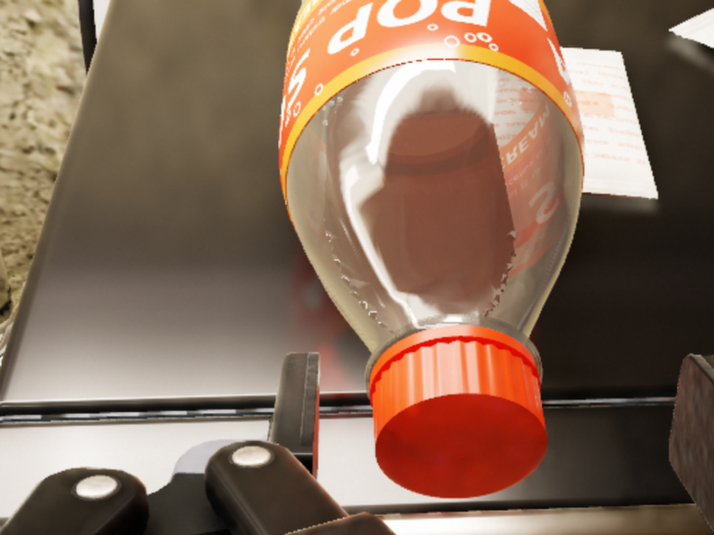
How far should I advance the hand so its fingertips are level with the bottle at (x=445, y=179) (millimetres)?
about 22 millimetres
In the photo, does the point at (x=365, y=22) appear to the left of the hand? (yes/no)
yes
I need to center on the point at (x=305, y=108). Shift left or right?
left
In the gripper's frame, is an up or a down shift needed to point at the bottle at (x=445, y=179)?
up
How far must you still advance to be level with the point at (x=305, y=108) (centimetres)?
about 5.4 centimetres
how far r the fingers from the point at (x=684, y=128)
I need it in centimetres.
about 17.5 centimetres
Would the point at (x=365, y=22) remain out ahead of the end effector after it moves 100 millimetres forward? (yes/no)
no
